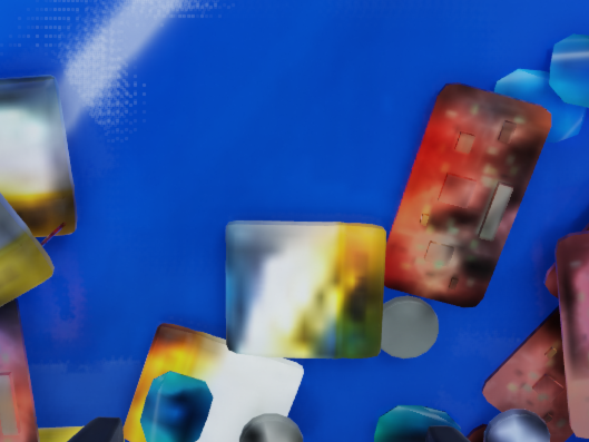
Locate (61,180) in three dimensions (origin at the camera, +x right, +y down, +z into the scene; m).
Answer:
(-0.034, -0.006, 0.153)

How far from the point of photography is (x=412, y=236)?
6.22 inches

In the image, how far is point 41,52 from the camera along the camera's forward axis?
0.151m

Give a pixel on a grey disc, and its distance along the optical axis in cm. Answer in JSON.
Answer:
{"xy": [410, 337], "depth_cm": 16.3}

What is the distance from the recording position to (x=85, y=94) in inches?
6.02

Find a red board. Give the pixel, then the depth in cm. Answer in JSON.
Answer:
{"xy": [430, 224], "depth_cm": 15.7}

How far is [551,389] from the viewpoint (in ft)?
0.545

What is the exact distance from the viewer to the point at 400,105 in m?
0.153

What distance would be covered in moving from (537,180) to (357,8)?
3.7 centimetres

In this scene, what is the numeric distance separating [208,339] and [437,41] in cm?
5.6

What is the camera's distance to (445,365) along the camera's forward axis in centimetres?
16.7

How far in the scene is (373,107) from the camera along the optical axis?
0.503ft

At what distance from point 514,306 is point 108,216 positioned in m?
0.063

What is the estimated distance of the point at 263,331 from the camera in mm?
161

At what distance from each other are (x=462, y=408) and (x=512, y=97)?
0.051 metres

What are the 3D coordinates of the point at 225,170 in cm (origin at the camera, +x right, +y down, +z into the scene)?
(-1.0, -0.7, 15.7)
